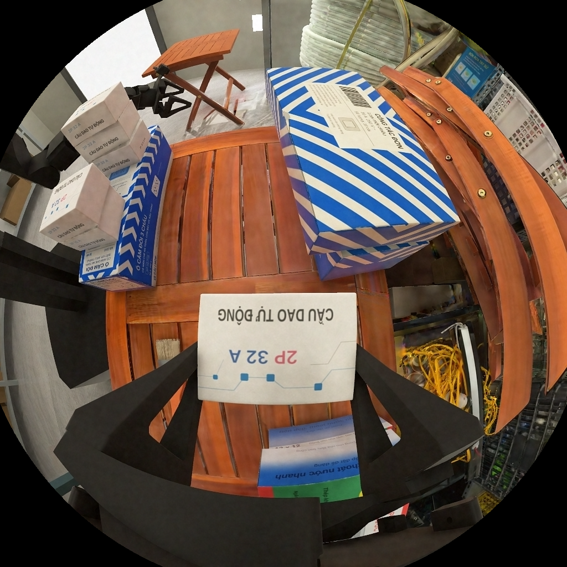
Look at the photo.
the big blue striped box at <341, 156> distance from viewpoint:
5.1 in.
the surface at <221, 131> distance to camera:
36.5 in.
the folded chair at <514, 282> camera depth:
5.2 in.
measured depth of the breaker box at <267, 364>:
3.6 in.
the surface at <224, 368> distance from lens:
3.6 in.
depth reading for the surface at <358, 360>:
3.5 in.
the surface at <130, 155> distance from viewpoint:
7.2 in.
